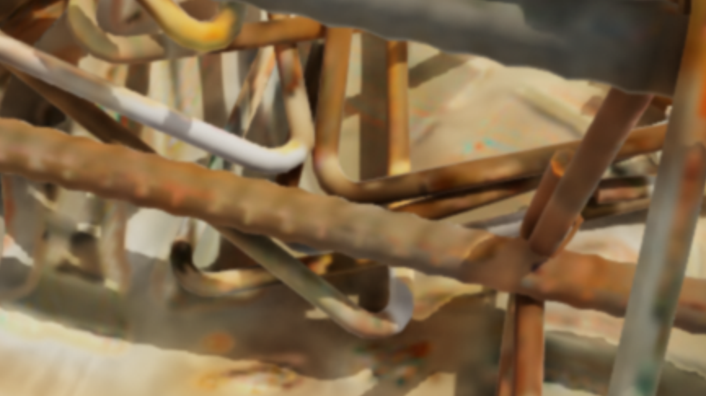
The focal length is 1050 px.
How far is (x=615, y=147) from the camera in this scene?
153 mm

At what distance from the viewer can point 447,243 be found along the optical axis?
192 mm

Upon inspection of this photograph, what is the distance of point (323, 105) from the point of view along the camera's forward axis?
0.688ft

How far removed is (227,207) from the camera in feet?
0.636

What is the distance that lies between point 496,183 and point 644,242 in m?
0.094

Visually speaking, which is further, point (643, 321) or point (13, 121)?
point (13, 121)

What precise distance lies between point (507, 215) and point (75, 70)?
0.093m

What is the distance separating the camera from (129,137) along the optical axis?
0.684 ft

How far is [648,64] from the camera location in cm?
11.6

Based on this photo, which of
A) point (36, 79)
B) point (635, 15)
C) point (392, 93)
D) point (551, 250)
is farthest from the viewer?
point (392, 93)

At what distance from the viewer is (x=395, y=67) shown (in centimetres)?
23.8

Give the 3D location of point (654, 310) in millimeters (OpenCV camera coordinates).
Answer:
(34, 13, 118)

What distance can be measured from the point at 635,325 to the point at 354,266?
10.6 centimetres

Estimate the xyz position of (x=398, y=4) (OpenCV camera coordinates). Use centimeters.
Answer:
(0.5, -2.2, 11.7)

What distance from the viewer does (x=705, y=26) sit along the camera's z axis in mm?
111

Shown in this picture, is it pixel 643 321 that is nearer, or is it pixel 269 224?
pixel 643 321
